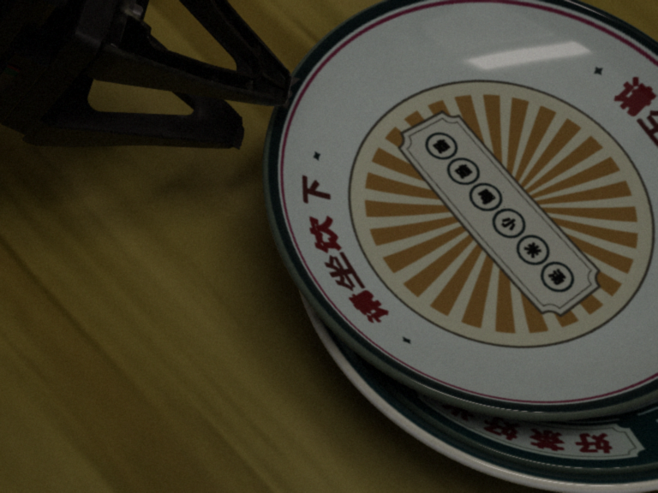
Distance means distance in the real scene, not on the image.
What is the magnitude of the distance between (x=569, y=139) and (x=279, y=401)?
15.4 cm

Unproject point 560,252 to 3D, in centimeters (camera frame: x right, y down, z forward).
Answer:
(8.7, 0.2, 49.1)

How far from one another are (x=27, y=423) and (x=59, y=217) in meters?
0.090

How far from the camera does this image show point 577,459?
0.444 metres

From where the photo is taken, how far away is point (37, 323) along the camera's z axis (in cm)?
49.7

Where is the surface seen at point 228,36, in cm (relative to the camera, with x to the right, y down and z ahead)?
(-3.5, -7.3, 45.5)

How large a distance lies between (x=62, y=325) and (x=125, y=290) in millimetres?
28

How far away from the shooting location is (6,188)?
52.8 centimetres

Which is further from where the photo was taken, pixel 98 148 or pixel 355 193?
pixel 98 148

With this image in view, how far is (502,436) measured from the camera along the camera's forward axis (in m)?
0.449

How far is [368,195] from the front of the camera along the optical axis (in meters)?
0.491

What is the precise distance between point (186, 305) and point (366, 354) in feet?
0.315

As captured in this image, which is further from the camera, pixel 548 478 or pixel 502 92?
pixel 502 92

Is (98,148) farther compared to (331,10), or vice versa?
(331,10)

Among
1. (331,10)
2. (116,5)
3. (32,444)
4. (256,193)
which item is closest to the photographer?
(116,5)

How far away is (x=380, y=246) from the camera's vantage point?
481mm

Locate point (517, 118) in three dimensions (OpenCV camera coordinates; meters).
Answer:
(0.075, -0.051, 0.519)

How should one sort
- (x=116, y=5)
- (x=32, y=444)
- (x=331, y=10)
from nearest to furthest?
(x=116, y=5) → (x=32, y=444) → (x=331, y=10)

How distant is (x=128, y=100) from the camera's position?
556 mm

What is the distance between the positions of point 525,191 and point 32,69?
194 millimetres

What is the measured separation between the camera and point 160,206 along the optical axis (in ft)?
1.736

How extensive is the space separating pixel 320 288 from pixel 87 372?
100mm

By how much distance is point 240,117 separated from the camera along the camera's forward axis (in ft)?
1.612
